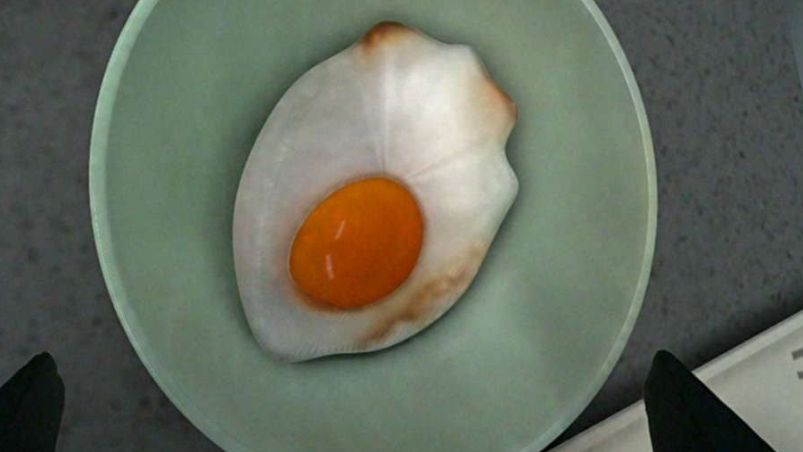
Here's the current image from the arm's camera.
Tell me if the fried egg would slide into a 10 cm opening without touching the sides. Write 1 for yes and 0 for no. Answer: 1
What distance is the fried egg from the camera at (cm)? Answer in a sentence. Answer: I'd estimate 21.2 cm.
